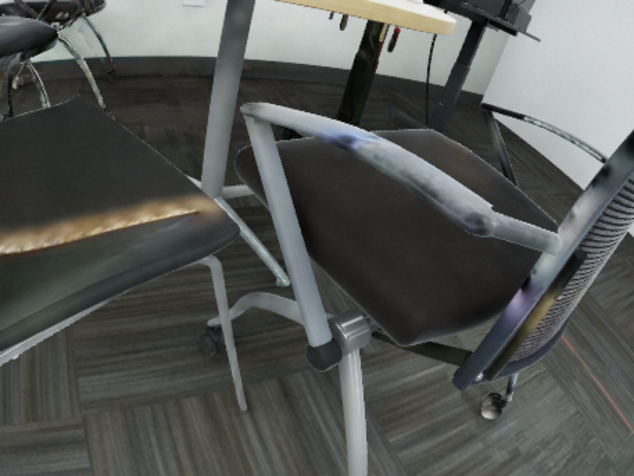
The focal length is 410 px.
Note to self: check how much farther point x=477, y=422 is from the camera than point x=321, y=122. Answer in cm.
Around 52.9 centimetres deeper.

Given point x=476, y=337 and point x=305, y=140, return the one closer to the camera.
Pretty sure it's point x=305, y=140.

Report the depth value at point x=400, y=361. Answer in cm.
The depth is 98.0 centimetres.

Can you tell how far point x=117, y=364 is from the camera? Answer in cm.
About 77.5 centimetres from the camera.

What depth would a depth sensor at the camera report for point x=114, y=36? Answer in cm.
Maybe 176.7 centimetres.

Estimate the true distance between point x=321, y=122 and point x=400, y=361. Answer in cm.
It comes to 78.0 centimetres.

